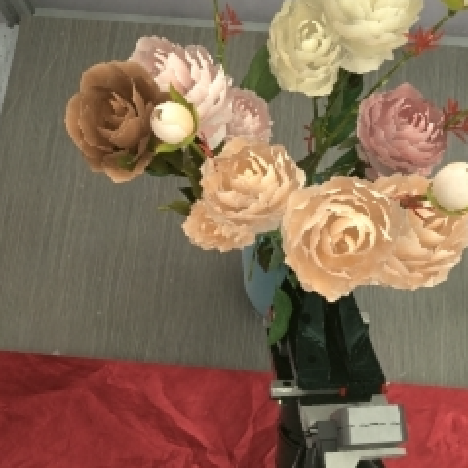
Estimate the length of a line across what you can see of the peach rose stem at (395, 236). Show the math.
Real span ~ 6.2 cm
Endpoints: (386, 177), (403, 288)
Apparent span = sqrt((403 - 386)**2 + (288 - 177)**2) = 112 px
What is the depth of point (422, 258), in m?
0.41
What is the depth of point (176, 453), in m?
0.77
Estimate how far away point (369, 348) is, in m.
0.52
